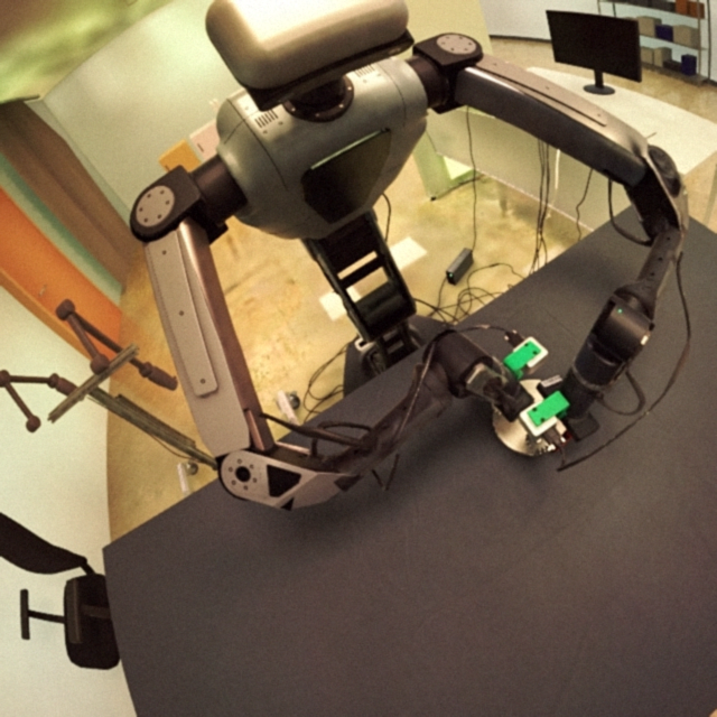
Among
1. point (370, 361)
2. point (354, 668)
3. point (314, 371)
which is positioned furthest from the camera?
point (314, 371)

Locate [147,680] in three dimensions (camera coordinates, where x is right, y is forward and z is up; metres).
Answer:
(-0.462, 0.502, -0.704)

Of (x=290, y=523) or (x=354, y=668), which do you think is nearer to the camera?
(x=354, y=668)

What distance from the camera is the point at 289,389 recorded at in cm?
202.0

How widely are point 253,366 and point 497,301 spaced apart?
1.766 metres

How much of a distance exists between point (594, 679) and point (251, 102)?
91.3 centimetres

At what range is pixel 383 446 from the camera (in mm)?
402

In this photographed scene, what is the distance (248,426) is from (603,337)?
0.422 meters

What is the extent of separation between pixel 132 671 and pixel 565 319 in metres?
1.218

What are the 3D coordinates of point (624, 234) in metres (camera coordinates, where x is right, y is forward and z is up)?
(0.411, 0.451, 0.191)

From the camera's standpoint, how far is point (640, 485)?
442 millimetres

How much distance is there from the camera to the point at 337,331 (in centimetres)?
213.2

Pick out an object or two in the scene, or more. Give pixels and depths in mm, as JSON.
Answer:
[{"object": "charger", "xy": [456, 270], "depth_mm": 1946}, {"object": "swivel chair", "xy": [99, 631], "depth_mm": 918}]

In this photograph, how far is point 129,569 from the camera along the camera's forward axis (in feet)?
2.238

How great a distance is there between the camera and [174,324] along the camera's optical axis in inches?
15.84

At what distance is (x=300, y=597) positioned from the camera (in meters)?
0.543

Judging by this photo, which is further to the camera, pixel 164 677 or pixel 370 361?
pixel 370 361

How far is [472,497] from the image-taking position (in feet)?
1.793
